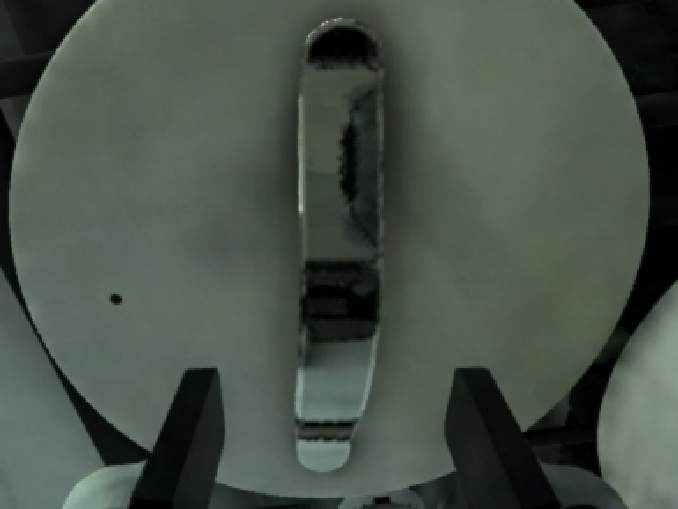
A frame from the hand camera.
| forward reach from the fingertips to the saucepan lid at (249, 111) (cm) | 4.9 |
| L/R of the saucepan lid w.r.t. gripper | left |
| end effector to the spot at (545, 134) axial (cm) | 5.0 |
